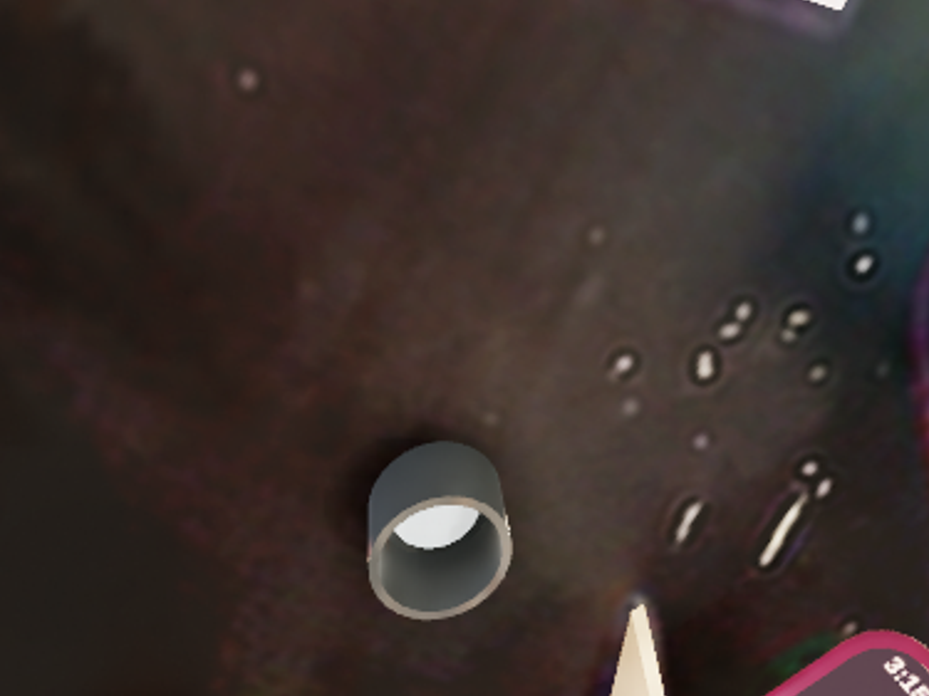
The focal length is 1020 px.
The estimated width of the dark grey hollow cylinder @ 414,504 is 2.2 cm.
From where the picture was taken, the dark grey hollow cylinder @ 414,504 is about 16.1 cm away.
